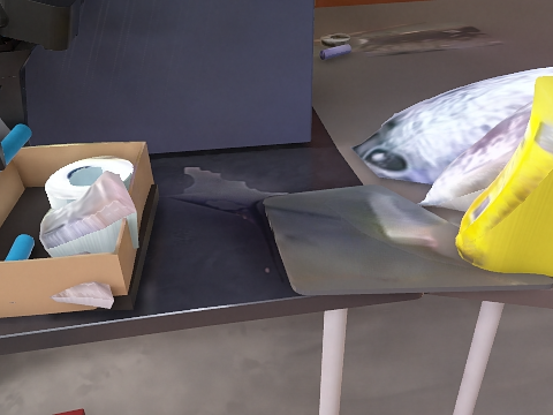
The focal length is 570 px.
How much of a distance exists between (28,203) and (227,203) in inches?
7.02

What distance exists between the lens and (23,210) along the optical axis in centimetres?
49.8

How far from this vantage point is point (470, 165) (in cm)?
51.1

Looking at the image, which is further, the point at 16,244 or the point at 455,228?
the point at 455,228

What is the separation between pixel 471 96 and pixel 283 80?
0.194 metres

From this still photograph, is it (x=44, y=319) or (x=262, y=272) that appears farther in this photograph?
(x=262, y=272)

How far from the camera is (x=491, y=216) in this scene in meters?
0.419

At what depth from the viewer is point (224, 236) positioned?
49.2cm

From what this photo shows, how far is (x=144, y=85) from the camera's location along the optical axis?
1.838 ft

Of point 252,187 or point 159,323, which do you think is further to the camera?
point 252,187

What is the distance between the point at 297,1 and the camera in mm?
536

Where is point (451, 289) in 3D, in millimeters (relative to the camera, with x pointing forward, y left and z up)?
(430, -132, -62)

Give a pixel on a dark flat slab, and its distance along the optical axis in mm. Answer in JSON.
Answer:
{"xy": [380, 221], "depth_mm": 498}

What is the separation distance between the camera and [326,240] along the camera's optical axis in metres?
0.477

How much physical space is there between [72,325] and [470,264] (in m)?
0.305

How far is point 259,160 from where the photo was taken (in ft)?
1.978

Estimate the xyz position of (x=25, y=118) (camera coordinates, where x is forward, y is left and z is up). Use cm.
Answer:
(47.0, 20.8, 7.4)

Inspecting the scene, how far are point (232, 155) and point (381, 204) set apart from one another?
180 mm
